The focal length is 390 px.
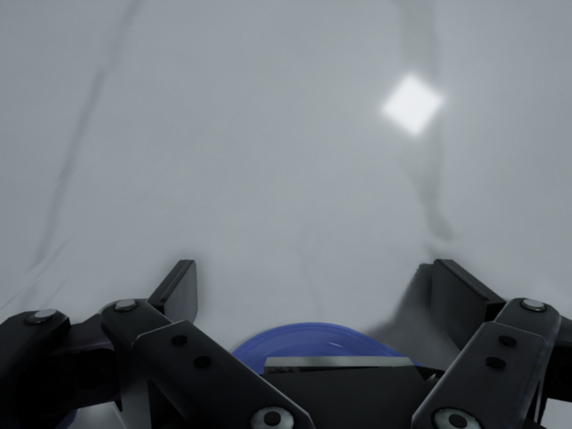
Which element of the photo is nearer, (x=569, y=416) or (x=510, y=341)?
(x=510, y=341)

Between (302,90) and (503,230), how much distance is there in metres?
0.09

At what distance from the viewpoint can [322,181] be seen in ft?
0.48

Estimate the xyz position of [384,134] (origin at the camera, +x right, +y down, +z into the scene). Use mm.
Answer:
(37, -30, 146)

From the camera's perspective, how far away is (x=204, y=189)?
0.478 ft

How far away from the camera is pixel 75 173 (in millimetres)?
146

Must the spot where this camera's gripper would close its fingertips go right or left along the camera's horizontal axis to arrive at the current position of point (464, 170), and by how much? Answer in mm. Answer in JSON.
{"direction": "right", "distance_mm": 57}

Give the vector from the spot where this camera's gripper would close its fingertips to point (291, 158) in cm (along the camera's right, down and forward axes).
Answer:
(-0.9, -4.4, -0.9)

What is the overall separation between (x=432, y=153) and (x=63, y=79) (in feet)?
0.47

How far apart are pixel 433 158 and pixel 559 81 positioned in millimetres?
56

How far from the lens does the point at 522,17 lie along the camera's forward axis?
0.14 m

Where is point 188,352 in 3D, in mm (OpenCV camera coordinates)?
(-17, 25, 69)

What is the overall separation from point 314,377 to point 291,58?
115 mm

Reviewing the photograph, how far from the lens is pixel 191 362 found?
66mm

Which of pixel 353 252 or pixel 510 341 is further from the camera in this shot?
pixel 353 252

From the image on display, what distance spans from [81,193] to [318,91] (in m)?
0.10

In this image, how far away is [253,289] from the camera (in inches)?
5.74

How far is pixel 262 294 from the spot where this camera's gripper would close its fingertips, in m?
0.02

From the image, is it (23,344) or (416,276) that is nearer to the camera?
(23,344)

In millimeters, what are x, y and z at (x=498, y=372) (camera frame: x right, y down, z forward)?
(35, 26, 64)

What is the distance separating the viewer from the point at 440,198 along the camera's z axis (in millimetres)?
145

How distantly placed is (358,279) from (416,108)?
68mm

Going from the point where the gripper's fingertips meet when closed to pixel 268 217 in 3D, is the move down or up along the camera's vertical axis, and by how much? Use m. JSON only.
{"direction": "up", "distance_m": 0.022}

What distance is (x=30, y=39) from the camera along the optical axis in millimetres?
146

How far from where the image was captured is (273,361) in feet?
0.26
